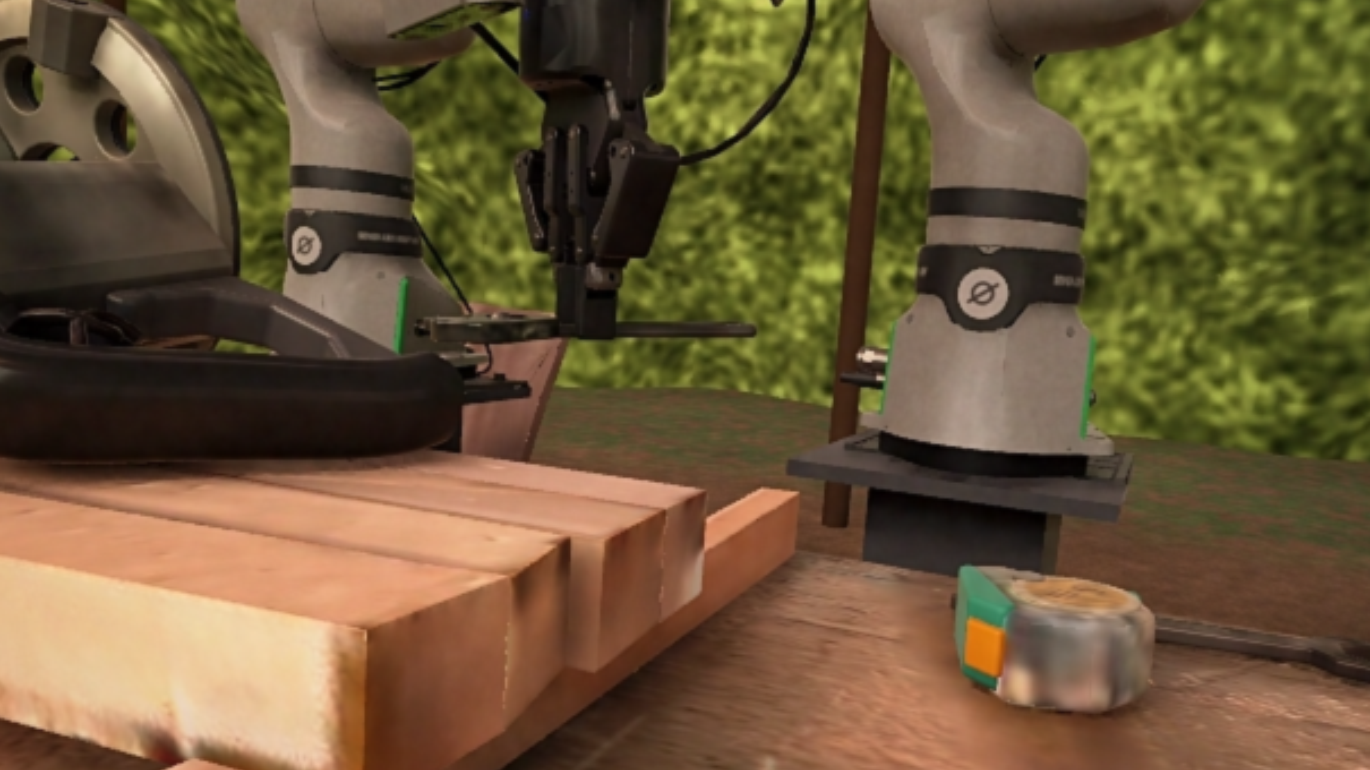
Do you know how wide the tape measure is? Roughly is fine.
A grasp on the tape measure requires a jaw opening of about 0.06 m.
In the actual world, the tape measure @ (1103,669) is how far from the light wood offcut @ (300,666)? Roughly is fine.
A string stretched from the tape measure @ (1103,669) to the light wood offcut @ (300,666) would measure 0.25 m.
